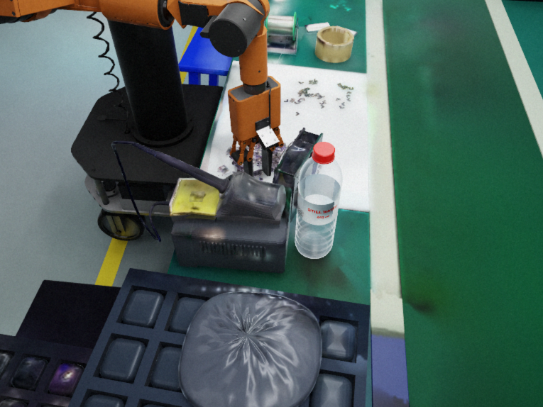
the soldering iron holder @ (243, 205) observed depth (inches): 27.4
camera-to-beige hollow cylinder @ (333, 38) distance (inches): 48.4
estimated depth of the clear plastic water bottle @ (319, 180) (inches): 26.2
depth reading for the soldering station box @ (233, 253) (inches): 29.2
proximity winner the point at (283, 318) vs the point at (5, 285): point at (283, 318)
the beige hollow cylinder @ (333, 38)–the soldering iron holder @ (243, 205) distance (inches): 28.0
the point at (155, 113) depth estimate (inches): 53.1
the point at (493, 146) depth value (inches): 39.0
